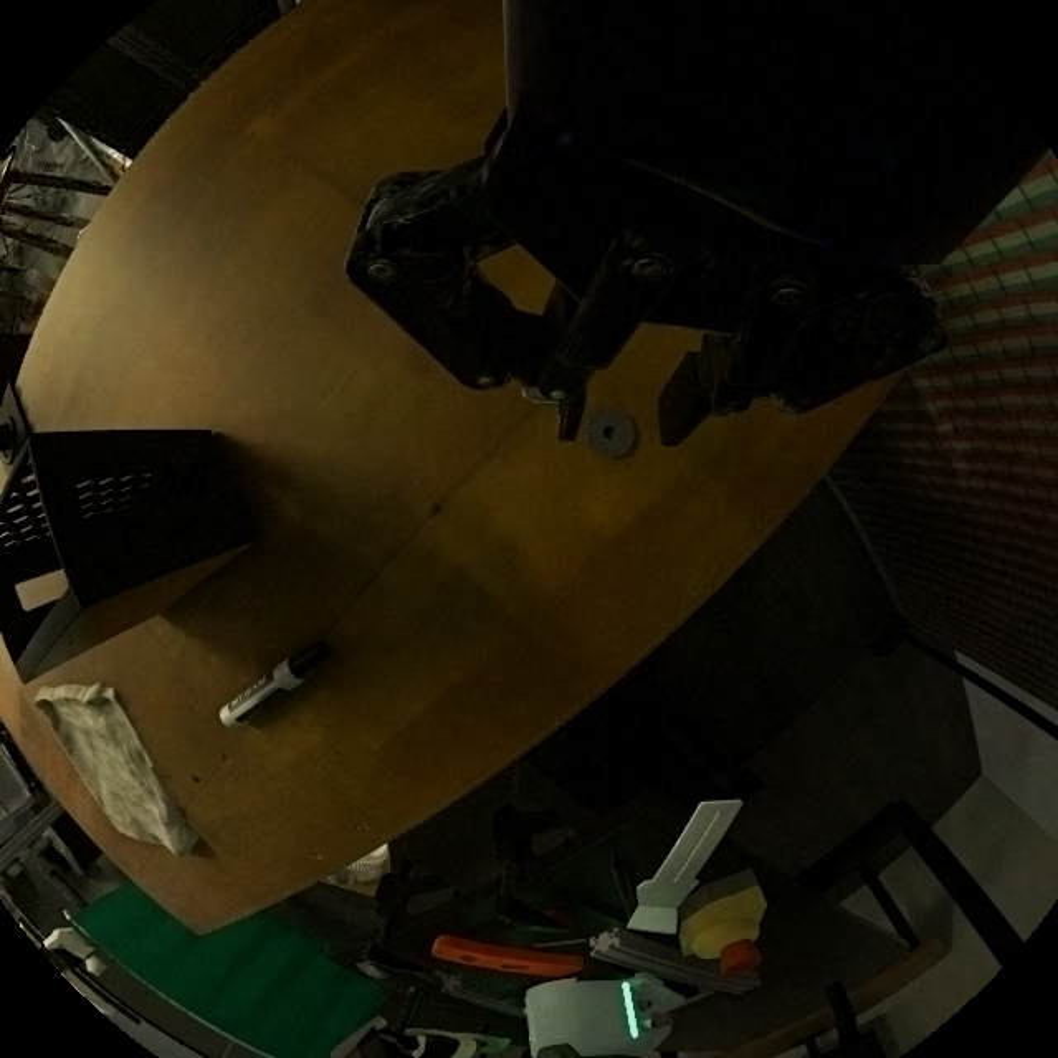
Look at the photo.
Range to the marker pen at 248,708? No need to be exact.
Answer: 24 cm
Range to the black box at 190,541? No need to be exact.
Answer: 18 cm
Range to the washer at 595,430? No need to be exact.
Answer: 22 cm
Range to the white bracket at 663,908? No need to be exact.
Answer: 33 cm
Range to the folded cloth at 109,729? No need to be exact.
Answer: 27 cm
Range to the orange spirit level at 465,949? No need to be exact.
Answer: 32 cm
